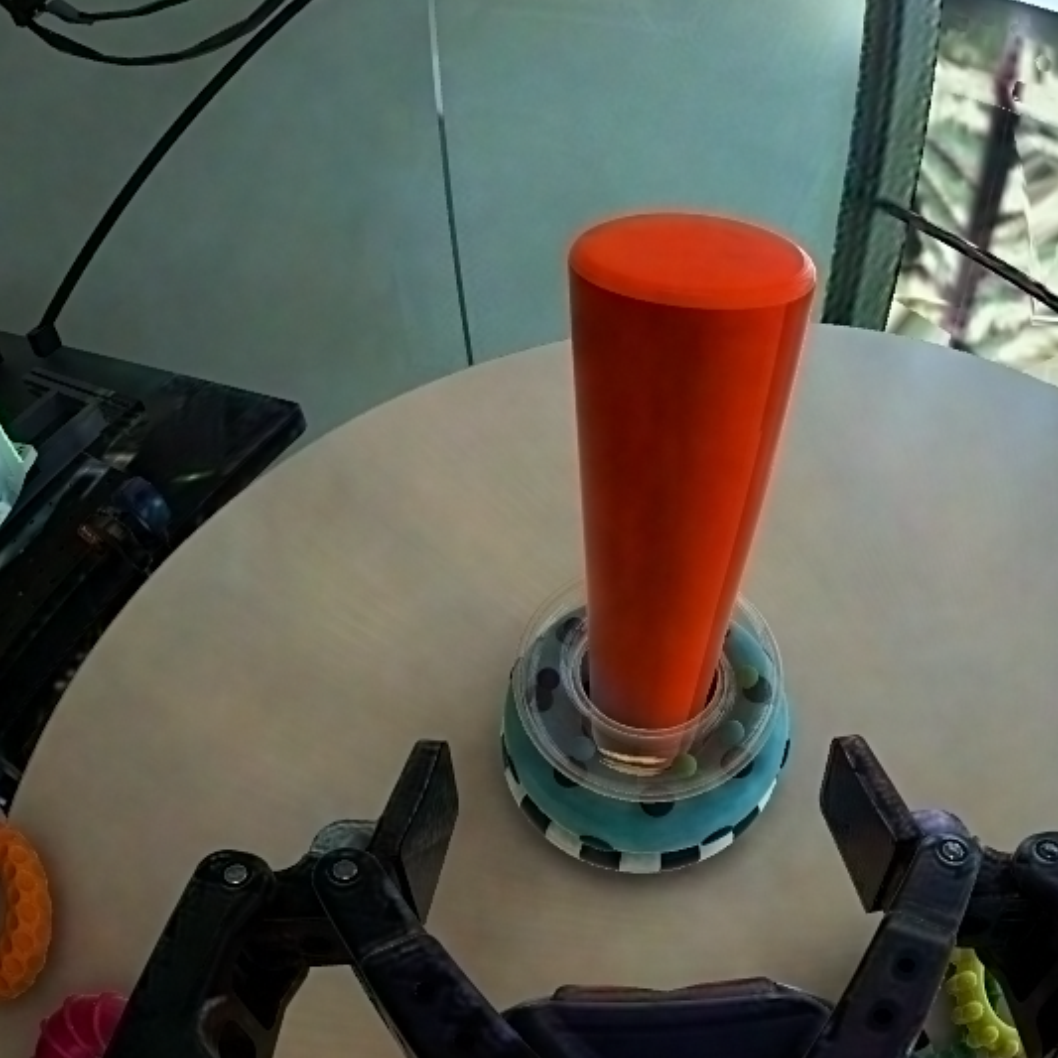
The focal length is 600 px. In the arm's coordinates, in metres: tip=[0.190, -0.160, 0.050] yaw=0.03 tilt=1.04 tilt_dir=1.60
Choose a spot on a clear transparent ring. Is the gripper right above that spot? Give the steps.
Clear transparent ring: at (656, 779)
Going straight down, the gripper lands at: (636, 765)
Gap right in the picture ≈ 0.005 m
Gap up in the picture ≈ -0.004 m
Picture right, in the arm's axes = (cos(yaw), sin(yaw)) = (cos(0.03), sin(0.03)) = (1.000, 0.030)
Picture up, in the arm's axes = (-sin(yaw), cos(yaw)) = (-0.030, 1.000)
Move = gap right · picture right + gap up · picture up = 0.005 · (1.000, 0.030) + (-0.004) · (-0.030, 1.000) = (0.005, -0.004) m
Target = tip + move = (0.190, -0.160) + (0.005, -0.004) = (0.195, -0.164) m
Length of the move = √(0.005² + (-0.004)²) = 0.006 m
Lined up (within 0.02 m)? 0.006 < 0.02, so yes
